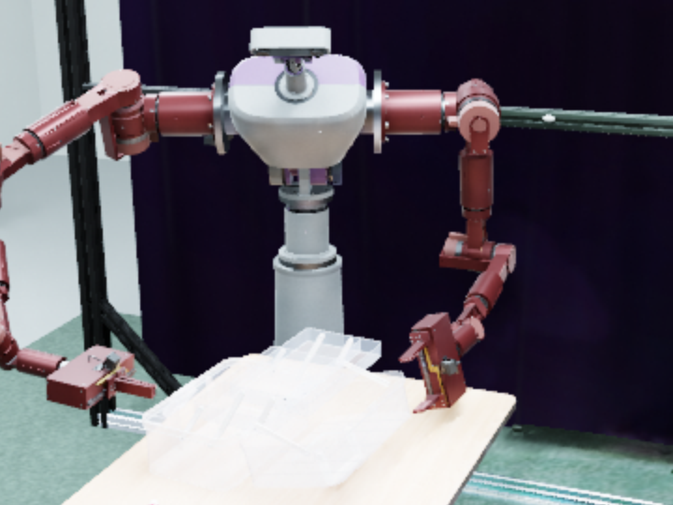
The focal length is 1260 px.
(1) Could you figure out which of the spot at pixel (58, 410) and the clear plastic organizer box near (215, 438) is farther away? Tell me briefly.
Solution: the spot at pixel (58, 410)
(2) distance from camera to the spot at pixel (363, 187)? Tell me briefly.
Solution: 12.0 ft from the camera.
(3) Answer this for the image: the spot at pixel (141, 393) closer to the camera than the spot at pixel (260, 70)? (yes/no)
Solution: Yes.
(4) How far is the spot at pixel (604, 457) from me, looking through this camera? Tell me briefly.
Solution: Roughly 11.6 ft.
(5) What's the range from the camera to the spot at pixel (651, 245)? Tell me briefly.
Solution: Close to 11.1 ft.
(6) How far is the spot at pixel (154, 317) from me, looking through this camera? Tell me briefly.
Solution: Estimated at 13.4 ft.
